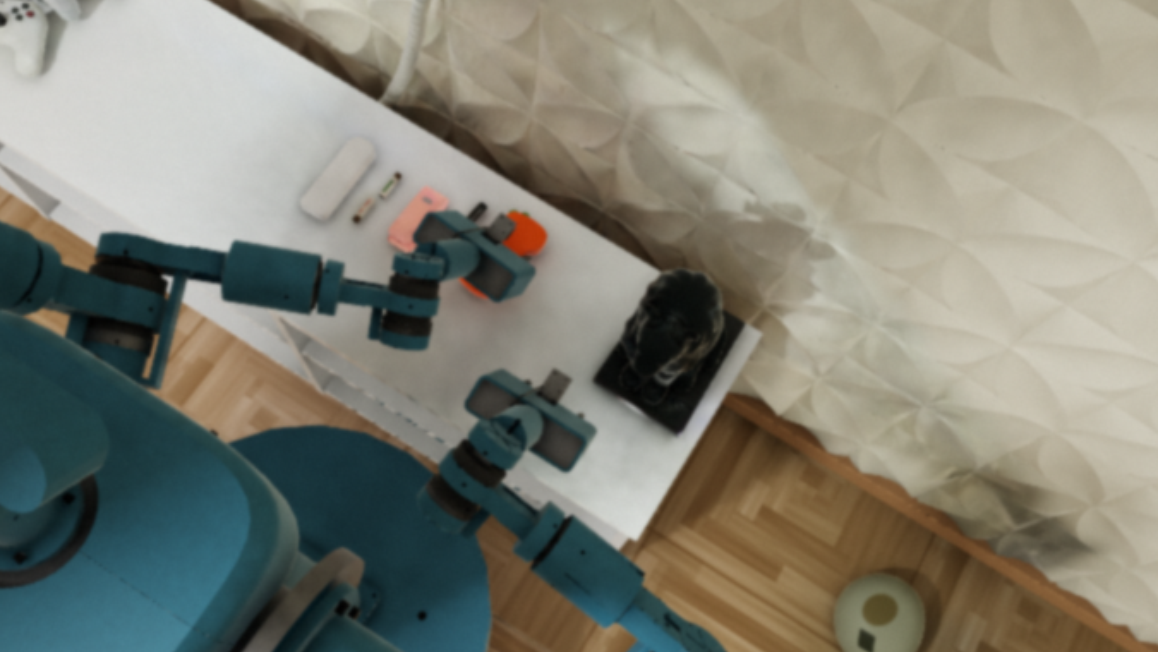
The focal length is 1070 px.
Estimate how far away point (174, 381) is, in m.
1.94
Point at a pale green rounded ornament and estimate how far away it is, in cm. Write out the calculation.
Position in the image: (865, 608)
Edge pixels: (833, 621), (924, 621)
Apparent size = 924 - 833 = 91 px
Physical size: about 15.4 cm
Depth = focal length * physical size / apparent size = 1070 * 15.4 / 91 = 181.1 cm
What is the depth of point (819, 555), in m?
1.95
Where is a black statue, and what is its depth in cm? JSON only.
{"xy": [671, 313], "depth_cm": 119.8}
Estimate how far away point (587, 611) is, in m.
1.04
